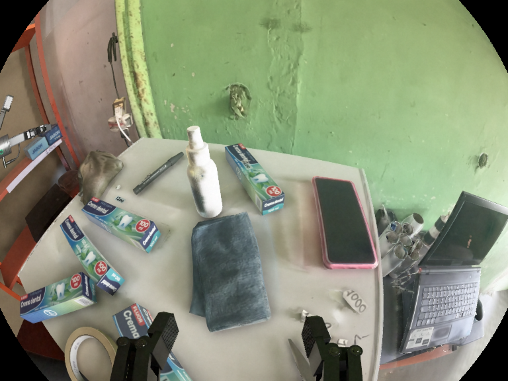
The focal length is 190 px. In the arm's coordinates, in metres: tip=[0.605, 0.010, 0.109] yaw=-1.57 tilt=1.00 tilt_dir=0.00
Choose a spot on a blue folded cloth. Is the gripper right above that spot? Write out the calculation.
Blue folded cloth: pixel (233, 280)
Spot straight below the gripper: (246, 338)
Gap right in the picture ≈ -0.015 m
Gap up in the picture ≈ 0.066 m
Picture right, in the arm's axes = (cos(yaw), sin(yaw)) = (cos(-1.57), sin(-1.57)) = (0.001, -1.000)
Picture up, in the arm's axes = (-sin(yaw), cos(yaw)) = (1.000, 0.001)
Move = gap right · picture right + gap up · picture up = -0.015 · (0.001, -1.000) + 0.066 · (1.000, 0.001) = (0.066, 0.015) m
New position = tip + move = (0.605, 0.010) + (0.066, 0.015) = (0.671, 0.025) m
Distance to move = √(0.066² + 0.015²) = 0.068 m
Lined up (within 0.02 m)? 0.068 ≥ 0.02, so no
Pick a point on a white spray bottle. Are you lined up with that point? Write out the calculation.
White spray bottle: pixel (202, 176)
Spot straight below the gripper: (246, 338)
Gap right in the picture ≈ -0.059 m
Gap up in the picture ≈ 0.179 m
Picture right, in the arm's axes = (cos(yaw), sin(yaw)) = (cos(-1.57), sin(-1.57)) = (0.001, -1.000)
Picture up, in the arm's axes = (-sin(yaw), cos(yaw)) = (1.000, 0.001)
Move = gap right · picture right + gap up · picture up = -0.059 · (0.001, -1.000) + 0.179 · (1.000, 0.001) = (0.179, 0.059) m
New position = tip + move = (0.605, 0.010) + (0.179, 0.059) = (0.784, 0.069) m
Distance to move = √(0.179² + 0.059²) = 0.188 m
Lined up (within 0.02 m)? 0.188 ≥ 0.02, so no
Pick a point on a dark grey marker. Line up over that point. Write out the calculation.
Dark grey marker: pixel (152, 177)
Spot straight below the gripper: (246, 338)
Gap right in the picture ≈ -0.205 m
Gap up in the picture ≈ 0.273 m
Picture right, in the arm's axes = (cos(yaw), sin(yaw)) = (cos(-1.57), sin(-1.57)) = (0.001, -1.000)
Picture up, in the arm's axes = (-sin(yaw), cos(yaw)) = (1.000, 0.001)
Move = gap right · picture right + gap up · picture up = -0.205 · (0.001, -1.000) + 0.273 · (1.000, 0.001) = (0.273, 0.205) m
New position = tip + move = (0.605, 0.010) + (0.273, 0.205) = (0.878, 0.215) m
Distance to move = √(0.273² + 0.205²) = 0.341 m
Lined up before the move (within 0.02 m)? 0.341 ≥ 0.02, so no
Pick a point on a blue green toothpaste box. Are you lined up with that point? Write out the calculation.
Blue green toothpaste box: pixel (83, 251)
Spot straight below the gripper: (246, 338)
Gap right in the picture ≈ -0.245 m
Gap up in the picture ≈ 0.070 m
Picture right, in the arm's axes = (cos(yaw), sin(yaw)) = (cos(-1.57), sin(-1.57)) = (0.001, -1.000)
Picture up, in the arm's axes = (-sin(yaw), cos(yaw)) = (1.000, 0.001)
Move = gap right · picture right + gap up · picture up = -0.245 · (0.001, -1.000) + 0.070 · (1.000, 0.001) = (0.070, 0.245) m
New position = tip + move = (0.605, 0.010) + (0.070, 0.245) = (0.675, 0.255) m
Distance to move = √(0.070² + 0.245²) = 0.255 m
Lined up (within 0.02 m)? 0.255 ≥ 0.02, so no
